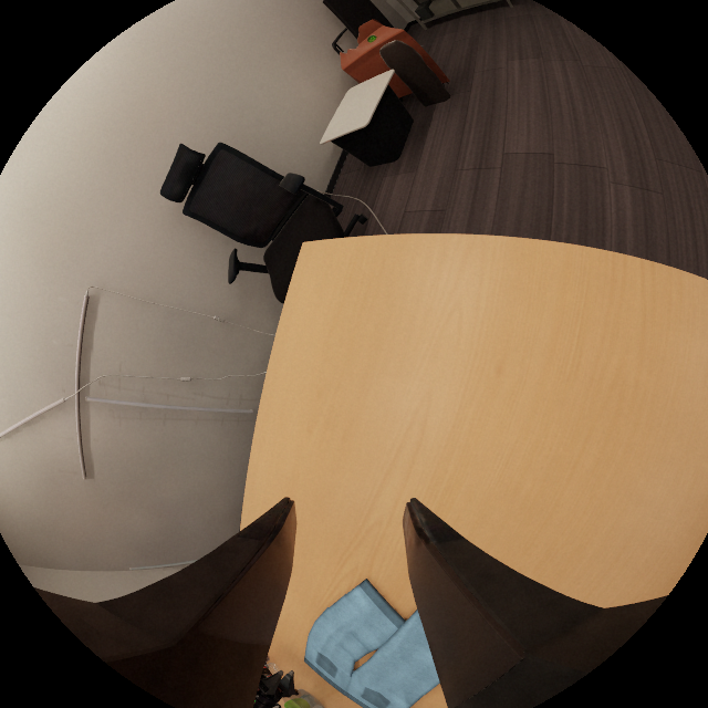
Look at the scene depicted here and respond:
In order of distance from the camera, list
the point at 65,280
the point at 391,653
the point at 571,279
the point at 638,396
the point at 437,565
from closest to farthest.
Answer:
the point at 437,565 < the point at 638,396 < the point at 571,279 < the point at 391,653 < the point at 65,280

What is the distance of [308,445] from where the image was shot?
0.449 m

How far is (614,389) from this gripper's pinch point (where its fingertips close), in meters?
0.260

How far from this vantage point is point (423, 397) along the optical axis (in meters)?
0.315

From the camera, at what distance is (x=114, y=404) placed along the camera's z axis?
1.138 metres

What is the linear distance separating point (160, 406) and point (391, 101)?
2300mm

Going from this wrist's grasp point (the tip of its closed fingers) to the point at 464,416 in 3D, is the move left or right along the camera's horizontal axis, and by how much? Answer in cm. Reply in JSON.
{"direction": "right", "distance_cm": 12.1}

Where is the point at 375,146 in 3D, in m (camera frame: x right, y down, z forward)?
(0.124, -1.190, 1.251)

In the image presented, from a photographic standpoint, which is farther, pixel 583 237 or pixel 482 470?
pixel 583 237

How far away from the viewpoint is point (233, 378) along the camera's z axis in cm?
169.6

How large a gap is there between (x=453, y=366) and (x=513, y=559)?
0.235 metres

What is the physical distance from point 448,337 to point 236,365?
5.391 feet

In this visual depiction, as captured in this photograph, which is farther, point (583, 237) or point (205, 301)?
point (205, 301)

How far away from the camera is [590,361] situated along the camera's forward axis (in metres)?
0.190

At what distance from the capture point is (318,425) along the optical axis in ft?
1.435

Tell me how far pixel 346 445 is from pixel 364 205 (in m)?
1.529

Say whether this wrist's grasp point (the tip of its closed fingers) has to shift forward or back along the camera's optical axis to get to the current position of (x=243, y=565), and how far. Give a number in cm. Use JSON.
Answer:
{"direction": "back", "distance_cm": 3.4}

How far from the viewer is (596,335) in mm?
187

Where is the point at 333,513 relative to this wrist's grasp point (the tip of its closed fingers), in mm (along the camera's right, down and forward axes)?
(-32, 208, 315)

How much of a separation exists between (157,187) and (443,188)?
4.948 ft

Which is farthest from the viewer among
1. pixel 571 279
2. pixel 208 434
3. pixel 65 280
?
pixel 208 434

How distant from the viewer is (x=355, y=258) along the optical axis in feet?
1.410

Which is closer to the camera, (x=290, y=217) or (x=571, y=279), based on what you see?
(x=571, y=279)

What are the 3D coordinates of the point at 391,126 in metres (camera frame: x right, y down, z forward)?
(0.217, -1.329, 1.200)

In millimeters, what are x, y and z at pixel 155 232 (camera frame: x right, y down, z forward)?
(-1072, -654, 1101)

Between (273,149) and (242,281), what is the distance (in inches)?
35.75

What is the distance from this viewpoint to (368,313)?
1.290ft
